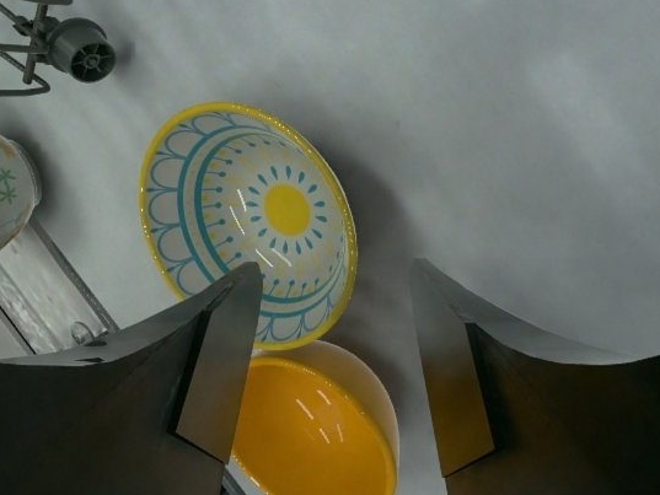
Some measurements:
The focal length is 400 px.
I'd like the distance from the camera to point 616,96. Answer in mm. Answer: 153 mm
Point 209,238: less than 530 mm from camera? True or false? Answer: true
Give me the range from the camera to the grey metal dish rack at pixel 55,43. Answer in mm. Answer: 217 mm
